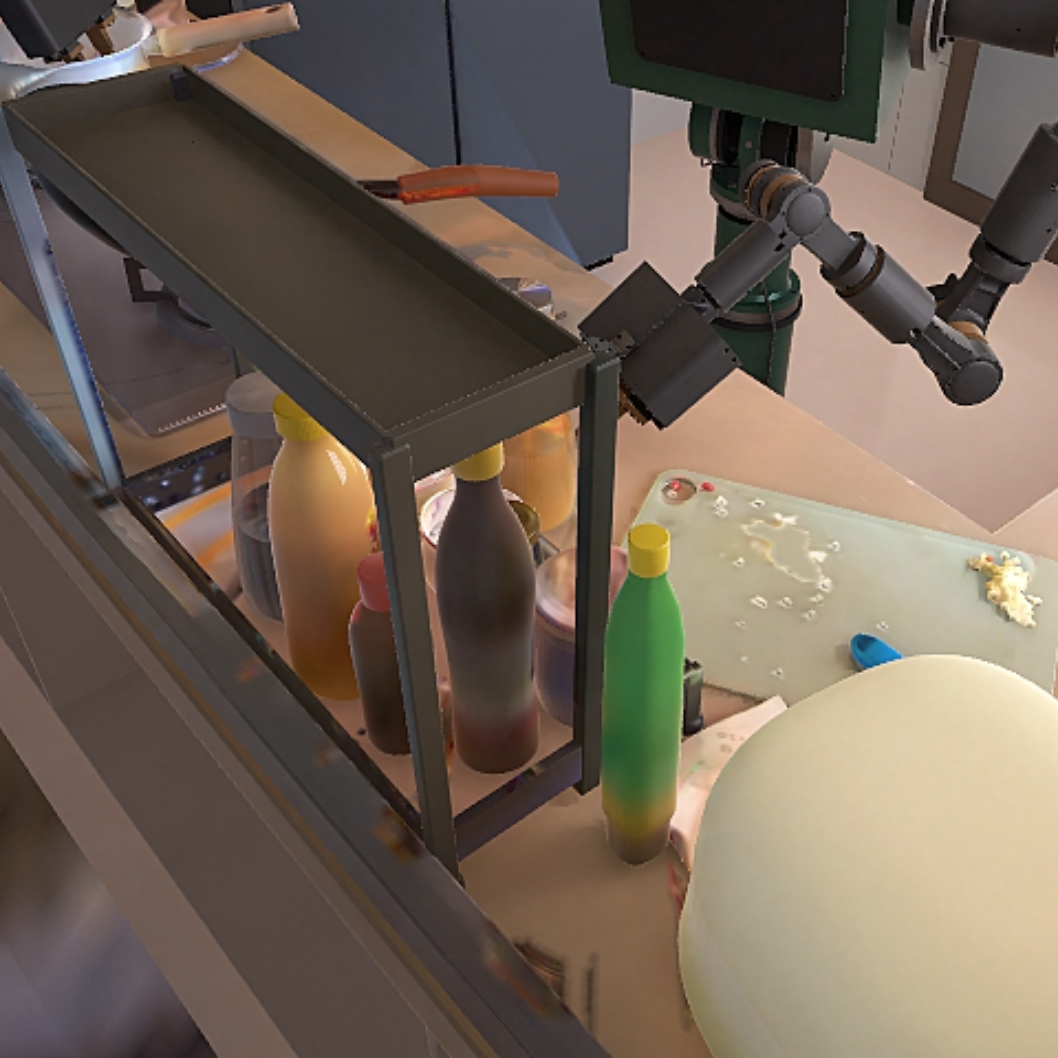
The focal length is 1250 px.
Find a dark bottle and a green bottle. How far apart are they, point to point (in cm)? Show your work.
Dark bottle: at (468, 576), depth: about 71.5 cm
Green bottle: at (638, 761), depth: about 74.0 cm
Offset across the image: about 14.6 cm
Depth offset = 74.0 - 71.5 = 2.5 cm
Total distance = sqrt(offset across the image^2 + depth offset^2) = sqrt(14.6^2 + 2.5^2) = 14.8 cm
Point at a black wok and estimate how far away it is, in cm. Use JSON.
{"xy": [463, 188], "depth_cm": 128.5}
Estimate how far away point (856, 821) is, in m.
0.60
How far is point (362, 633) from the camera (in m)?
0.77
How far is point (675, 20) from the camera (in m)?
1.32
